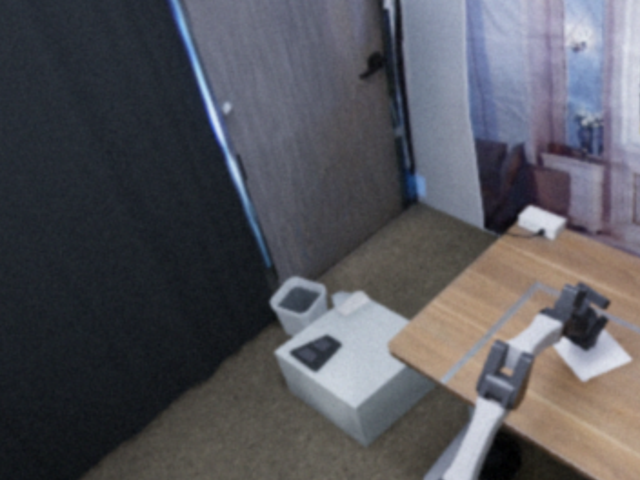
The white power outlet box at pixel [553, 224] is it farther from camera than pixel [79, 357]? No
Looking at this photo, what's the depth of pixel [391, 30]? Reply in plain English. In this image, the depth of pixel [391, 30] is roughly 2.92 metres.
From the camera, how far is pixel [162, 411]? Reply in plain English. From the viewpoint of this photo, pixel [162, 411] is 2.87 metres away.
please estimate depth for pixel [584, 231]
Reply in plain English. The distance from the camera to pixel [584, 231] is 1.94 metres.
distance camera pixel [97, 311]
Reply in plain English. From the viewpoint of this photo, pixel [97, 311] is 2.42 metres away.
